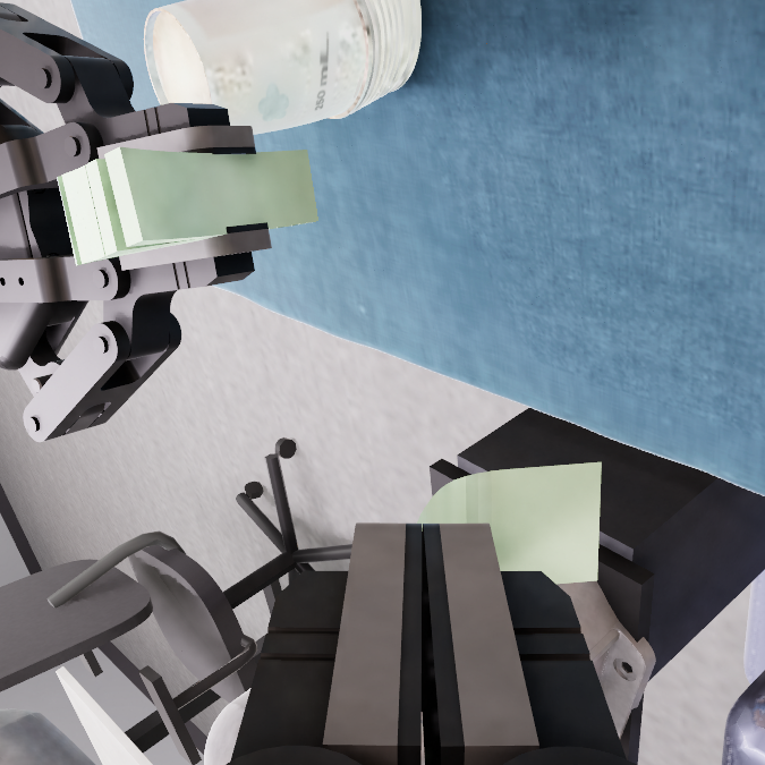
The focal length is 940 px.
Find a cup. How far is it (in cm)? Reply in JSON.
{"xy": [251, 30], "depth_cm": 40.3}
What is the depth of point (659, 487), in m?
0.574
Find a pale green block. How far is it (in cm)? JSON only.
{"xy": [164, 189], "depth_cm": 21.1}
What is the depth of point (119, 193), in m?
0.199
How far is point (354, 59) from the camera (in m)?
0.431
